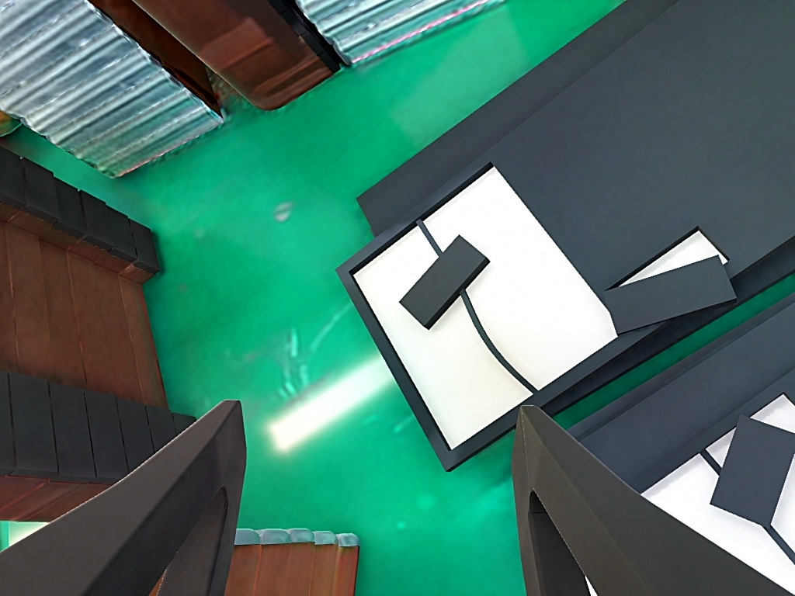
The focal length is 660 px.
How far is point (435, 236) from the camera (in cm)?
26.2
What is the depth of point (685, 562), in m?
0.068
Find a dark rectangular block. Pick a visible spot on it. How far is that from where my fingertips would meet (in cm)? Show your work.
Where the fingertips would meet: pixel (380, 429), depth ≈ 11.9 cm
Dark rectangular block: pixel (466, 257), depth ≈ 24.6 cm
Forward = object depth - fingertip depth = 24.6 - 11.9 = 12.7 cm
Right of the fingertips ≈ 2.9 cm
Down from the fingertips ≈ -3.9 cm
Total distance = √(forward² + right² + down²) = √(12.7² + 2.9² + (-3.9)²) = 13.6 cm
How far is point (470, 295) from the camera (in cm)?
24.8
